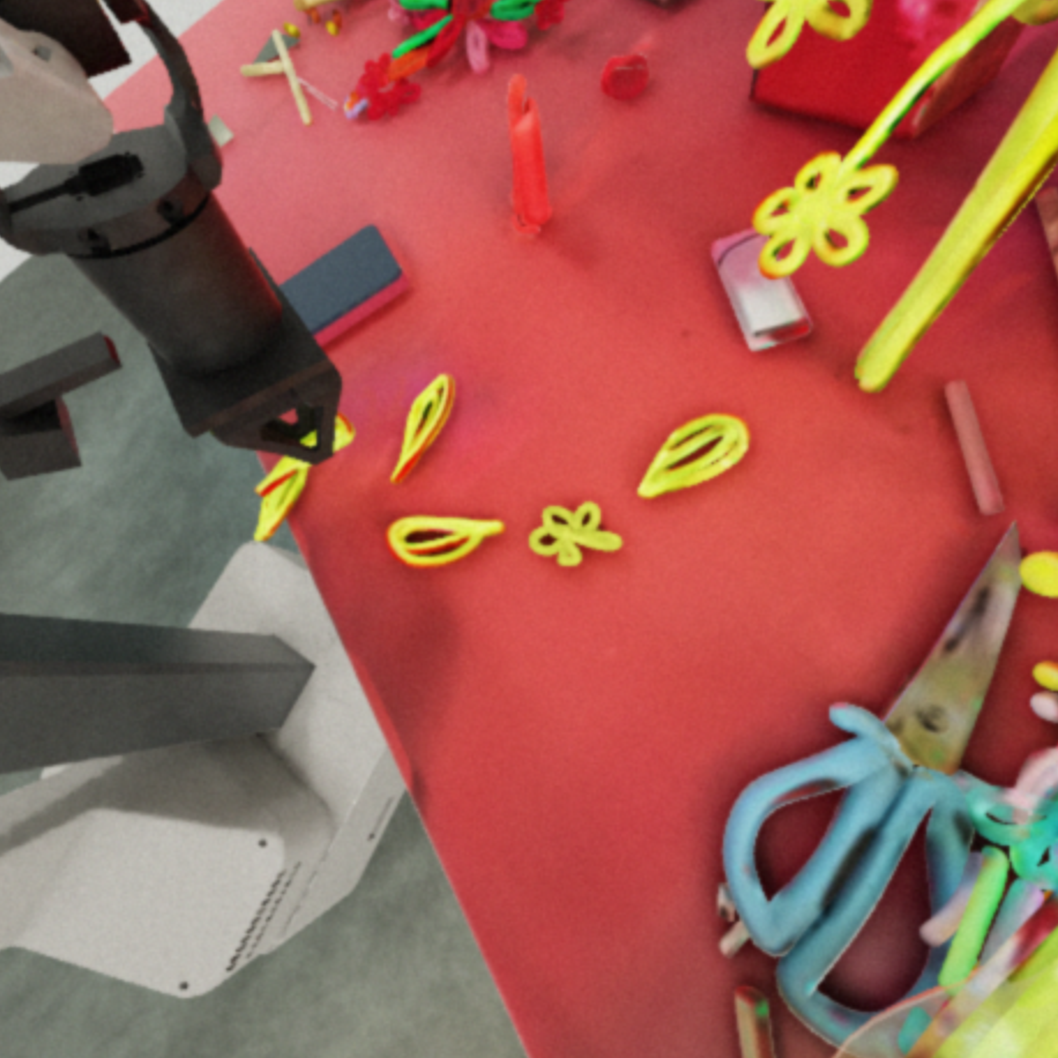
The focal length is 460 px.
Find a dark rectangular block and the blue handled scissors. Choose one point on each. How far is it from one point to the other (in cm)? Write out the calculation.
Dark rectangular block: pixel (349, 280), depth ≈ 36.6 cm
Blue handled scissors: pixel (892, 786), depth ≈ 18.0 cm
Offset in the image plane ≈ 40.0 cm
Depth offset = 36.6 - 18.0 = 18.6 cm
Distance = √(offset in the image plane² + depth offset²) = √(40.0² + 18.6²) = 44.1 cm
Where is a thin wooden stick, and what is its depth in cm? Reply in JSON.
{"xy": [1052, 202], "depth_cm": 24.0}
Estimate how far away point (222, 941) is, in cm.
58.9
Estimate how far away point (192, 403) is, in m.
0.194
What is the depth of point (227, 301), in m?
0.185
